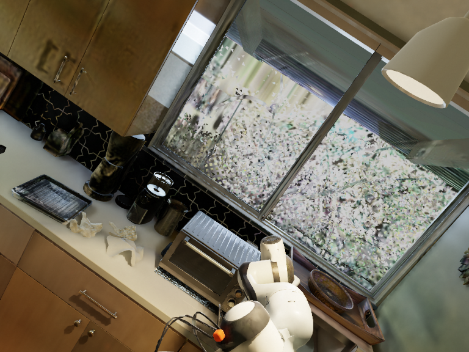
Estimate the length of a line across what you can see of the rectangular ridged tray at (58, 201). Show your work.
Physical size ≈ 24.3 cm
Endpoints: (30, 185), (77, 212)
Size in pixels = sqrt((77 - 30)^2 + (212 - 185)^2) = 54 px
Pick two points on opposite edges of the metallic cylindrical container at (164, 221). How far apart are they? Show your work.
Physical size ≈ 21.7 cm
Endpoints: (157, 232), (179, 201)
Size in pixels = sqrt((179 - 157)^2 + (232 - 201)^2) = 38 px
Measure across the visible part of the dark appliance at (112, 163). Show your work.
Physical size ≈ 15.3 cm
Endpoints: (102, 158), (127, 171)
Size in pixels = sqrt((127 - 102)^2 + (171 - 158)^2) = 28 px
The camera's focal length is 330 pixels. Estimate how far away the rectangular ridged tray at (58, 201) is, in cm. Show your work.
Distance from the camera = focal length * physical size / size in pixels = 330 * 24.3 / 54 = 148.5 cm
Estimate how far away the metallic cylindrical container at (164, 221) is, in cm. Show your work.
Distance from the camera = focal length * physical size / size in pixels = 330 * 21.7 / 38 = 188.4 cm
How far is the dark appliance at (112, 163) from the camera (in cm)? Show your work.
Distance from the camera = focal length * physical size / size in pixels = 330 * 15.3 / 28 = 180.3 cm
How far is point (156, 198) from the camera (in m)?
1.815
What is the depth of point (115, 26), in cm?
146.9
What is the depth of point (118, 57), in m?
1.492
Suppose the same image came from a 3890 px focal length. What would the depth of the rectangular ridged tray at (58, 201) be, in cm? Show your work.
Distance from the camera = focal length * physical size / size in pixels = 3890 * 24.3 / 54 = 1750.5 cm
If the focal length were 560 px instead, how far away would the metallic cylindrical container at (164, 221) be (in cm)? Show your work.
Distance from the camera = focal length * physical size / size in pixels = 560 * 21.7 / 38 = 319.8 cm
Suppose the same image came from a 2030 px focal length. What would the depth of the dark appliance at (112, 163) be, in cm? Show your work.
Distance from the camera = focal length * physical size / size in pixels = 2030 * 15.3 / 28 = 1109.2 cm
